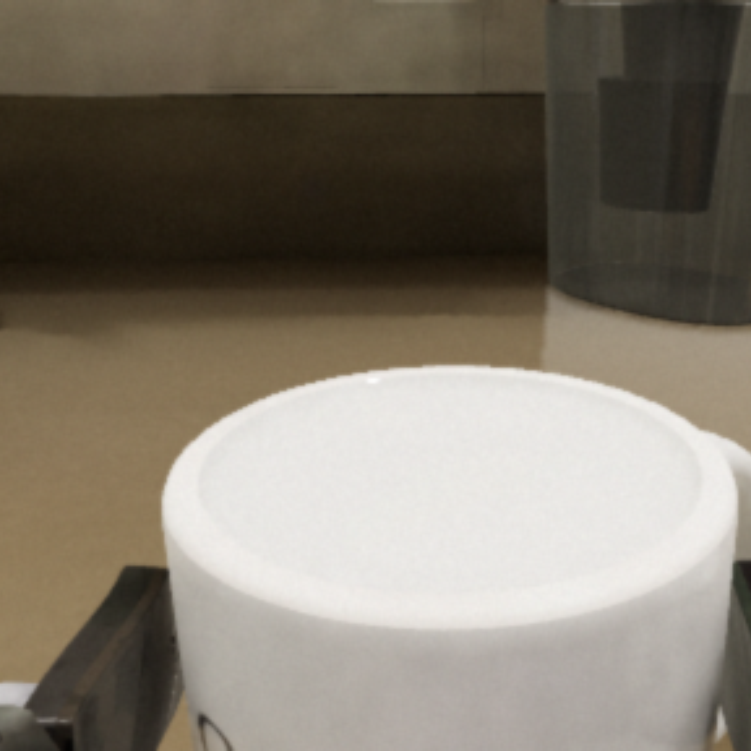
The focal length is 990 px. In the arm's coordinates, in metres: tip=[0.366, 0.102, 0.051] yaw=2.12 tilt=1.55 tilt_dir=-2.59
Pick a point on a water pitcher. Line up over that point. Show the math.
Water pitcher: at (707, 152)
Going straight down, the gripper lands: below the image
Gap right in the image ≈ 0.117 m
Gap up in the image ≈ 0.355 m
Image right, in the arm's axes = (cos(yaw), sin(yaw)) = (cos(2.12), sin(2.12)) = (-0.522, 0.853)
Image up, in the arm's axes = (-sin(yaw), cos(yaw)) = (-0.853, -0.522)
Move = gap right × image right + gap up × image up = 0.117 × (-0.522, 0.853) + 0.355 × (-0.853, -0.522) = (-0.364, -0.086) m
Goal = tip + move = (0.366, 0.102) + (-0.364, -0.086) = (0.002, 0.016) m
Length of the move = √((-0.364)² + (-0.086)²) = 0.374 m
Lined up before the move (within 0.02 m)? 0.374 ≥ 0.02, so no
